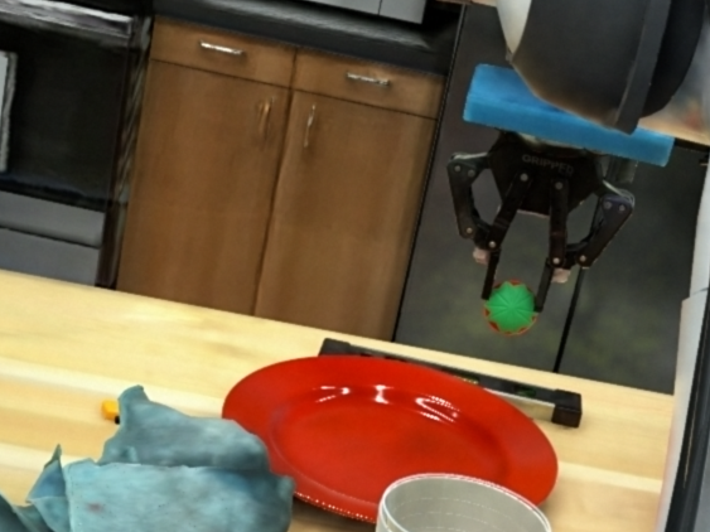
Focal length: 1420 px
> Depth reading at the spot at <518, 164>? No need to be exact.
100 centimeters from the camera.
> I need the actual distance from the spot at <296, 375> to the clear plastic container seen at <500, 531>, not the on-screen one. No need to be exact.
Best guess: 35 centimeters.
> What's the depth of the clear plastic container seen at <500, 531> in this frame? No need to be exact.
84 centimeters.
